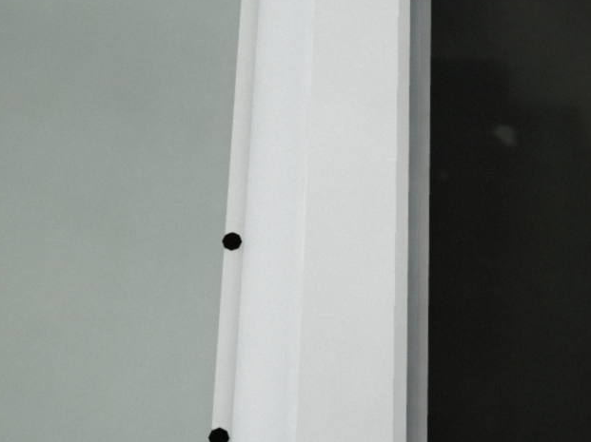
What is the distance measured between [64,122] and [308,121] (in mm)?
42

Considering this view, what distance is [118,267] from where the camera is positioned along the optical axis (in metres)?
0.150

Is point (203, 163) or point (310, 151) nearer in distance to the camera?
point (310, 151)

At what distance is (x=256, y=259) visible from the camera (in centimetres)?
14.6

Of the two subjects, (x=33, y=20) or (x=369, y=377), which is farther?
(x=33, y=20)

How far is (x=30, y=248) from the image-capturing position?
15.1cm

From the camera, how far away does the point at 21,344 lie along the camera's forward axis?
0.147 meters

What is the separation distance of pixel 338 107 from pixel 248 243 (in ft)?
0.083

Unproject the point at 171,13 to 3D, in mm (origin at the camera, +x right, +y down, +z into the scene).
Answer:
(-18, -30, 163)

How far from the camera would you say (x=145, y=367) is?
0.145 m

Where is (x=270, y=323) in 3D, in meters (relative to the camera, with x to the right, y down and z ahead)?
(-0.003, 0.013, 0.139)

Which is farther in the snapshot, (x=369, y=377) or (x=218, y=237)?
(x=218, y=237)

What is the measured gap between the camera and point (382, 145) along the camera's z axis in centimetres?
13.2

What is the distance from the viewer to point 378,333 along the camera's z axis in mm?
124

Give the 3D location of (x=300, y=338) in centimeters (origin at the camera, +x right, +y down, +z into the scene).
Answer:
(0.1, 1.3, 12.4)

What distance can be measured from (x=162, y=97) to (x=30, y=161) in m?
0.020

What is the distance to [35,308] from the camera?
0.148 m

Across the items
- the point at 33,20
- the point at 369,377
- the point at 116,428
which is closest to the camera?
the point at 369,377

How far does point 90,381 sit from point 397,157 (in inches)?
1.95

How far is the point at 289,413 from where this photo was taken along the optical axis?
0.126 m

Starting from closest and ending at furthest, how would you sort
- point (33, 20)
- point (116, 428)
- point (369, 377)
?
point (369, 377), point (116, 428), point (33, 20)

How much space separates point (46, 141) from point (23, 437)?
4.1 cm
